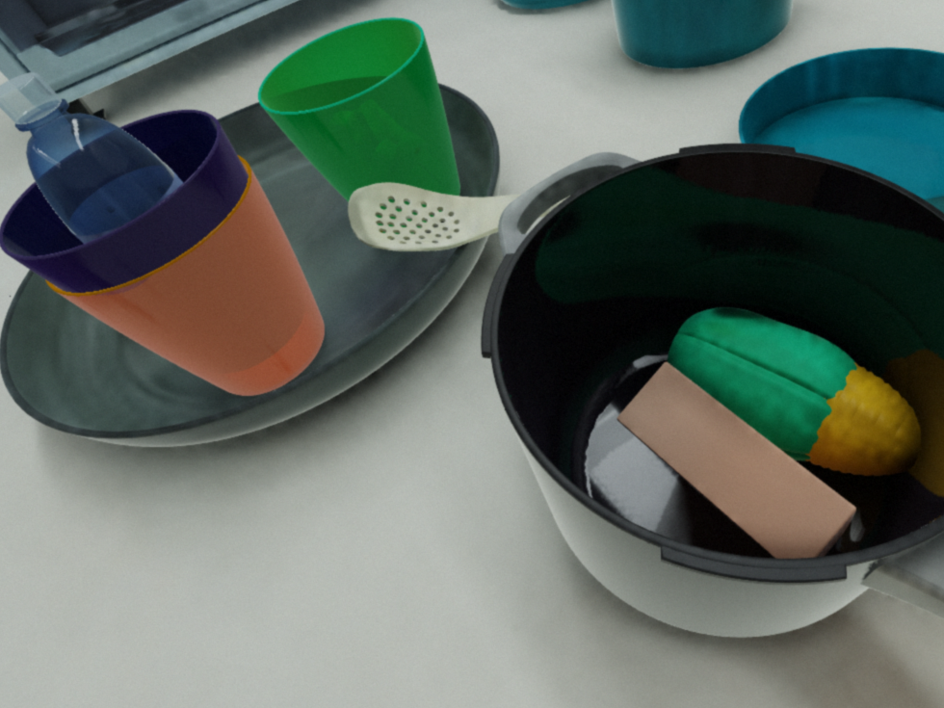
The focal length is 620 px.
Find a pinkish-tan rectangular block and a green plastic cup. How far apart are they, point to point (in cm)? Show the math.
Pinkish-tan rectangular block: pixel (751, 469), depth: about 12.1 cm
Green plastic cup: pixel (369, 91), depth: about 24.5 cm
Difference across the image: about 16.9 cm
Depth difference = 24.5 - 12.1 = 12.4 cm
Total distance = sqrt(difference across the image^2 + depth difference^2) = sqrt(16.9^2 + 12.4^2) = 21.0 cm
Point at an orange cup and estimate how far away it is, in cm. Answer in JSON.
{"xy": [226, 332], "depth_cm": 22.8}
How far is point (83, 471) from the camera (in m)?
0.27
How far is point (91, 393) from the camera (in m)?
0.29
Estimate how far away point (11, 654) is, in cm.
22.3
